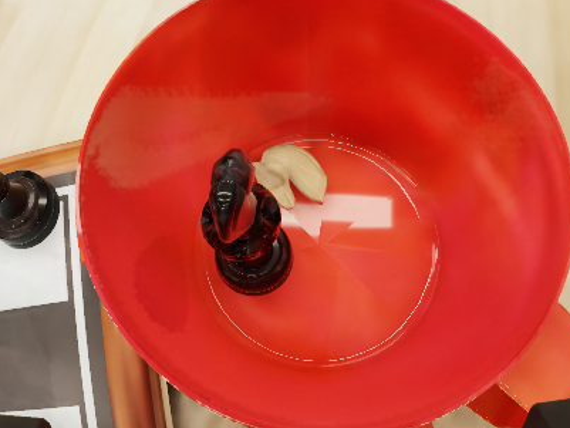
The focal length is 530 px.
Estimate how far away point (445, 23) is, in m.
0.153
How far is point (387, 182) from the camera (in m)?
0.215
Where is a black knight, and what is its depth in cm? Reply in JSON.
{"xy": [262, 250], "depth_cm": 16.2}
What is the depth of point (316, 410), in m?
0.151
